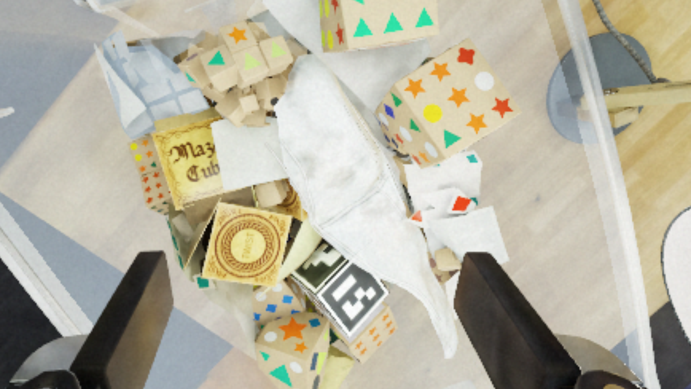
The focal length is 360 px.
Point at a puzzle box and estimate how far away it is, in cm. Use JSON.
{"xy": [238, 257], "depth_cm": 27.3}
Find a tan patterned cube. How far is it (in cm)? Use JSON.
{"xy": [435, 126], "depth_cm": 21.7}
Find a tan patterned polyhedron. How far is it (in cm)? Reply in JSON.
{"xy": [279, 359], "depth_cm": 33.8}
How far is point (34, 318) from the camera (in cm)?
129.0
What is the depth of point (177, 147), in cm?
26.4
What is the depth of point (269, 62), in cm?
22.1
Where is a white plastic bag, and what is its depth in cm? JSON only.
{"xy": [339, 147], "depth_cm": 23.1}
